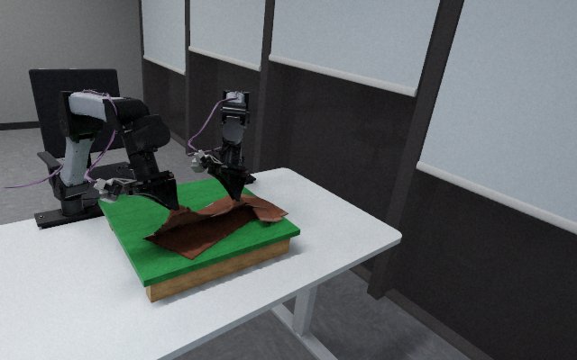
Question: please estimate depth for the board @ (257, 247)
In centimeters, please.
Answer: 101.7 cm.

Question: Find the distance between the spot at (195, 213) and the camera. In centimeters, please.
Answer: 91.7 cm.

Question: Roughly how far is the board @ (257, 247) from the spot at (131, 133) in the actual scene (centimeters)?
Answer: 45.8 cm.

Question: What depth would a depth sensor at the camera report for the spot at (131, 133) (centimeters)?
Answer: 80.1 cm.

